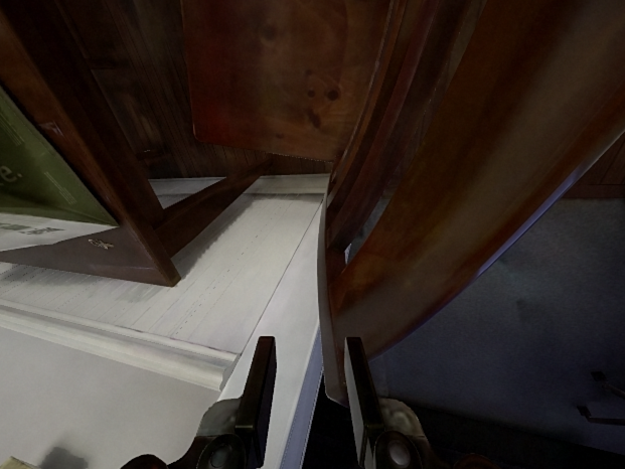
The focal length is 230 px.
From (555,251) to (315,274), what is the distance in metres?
1.16

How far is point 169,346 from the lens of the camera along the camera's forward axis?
41.7 cm

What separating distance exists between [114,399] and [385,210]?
0.50m

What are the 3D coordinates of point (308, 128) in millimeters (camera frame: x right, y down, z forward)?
(-11, -269, 572)

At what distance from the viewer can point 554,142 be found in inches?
3.31

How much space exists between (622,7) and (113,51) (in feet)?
5.23

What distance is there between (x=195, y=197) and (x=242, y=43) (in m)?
0.42

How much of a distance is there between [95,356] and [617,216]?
5.467ft

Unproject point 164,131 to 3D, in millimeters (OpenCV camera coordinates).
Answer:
(-783, -546, 1187)

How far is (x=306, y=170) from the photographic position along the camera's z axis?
3.624 ft

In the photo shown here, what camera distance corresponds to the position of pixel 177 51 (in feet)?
3.15

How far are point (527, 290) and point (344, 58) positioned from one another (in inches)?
53.81

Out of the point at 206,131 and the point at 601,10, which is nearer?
the point at 601,10

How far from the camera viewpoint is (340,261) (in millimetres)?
279

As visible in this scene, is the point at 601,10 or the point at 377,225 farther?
the point at 377,225

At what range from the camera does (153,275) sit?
548 mm

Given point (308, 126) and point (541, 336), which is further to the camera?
point (541, 336)

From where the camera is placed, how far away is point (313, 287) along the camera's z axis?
1.637ft

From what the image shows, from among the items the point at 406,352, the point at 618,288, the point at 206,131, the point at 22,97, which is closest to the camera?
the point at 22,97

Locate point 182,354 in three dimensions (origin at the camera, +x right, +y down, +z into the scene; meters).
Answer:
(-0.226, 0.208, 0.391)

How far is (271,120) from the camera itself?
585 mm

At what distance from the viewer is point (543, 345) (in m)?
1.31

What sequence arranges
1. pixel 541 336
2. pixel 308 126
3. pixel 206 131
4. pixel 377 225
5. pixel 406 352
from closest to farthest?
pixel 377 225
pixel 308 126
pixel 206 131
pixel 541 336
pixel 406 352
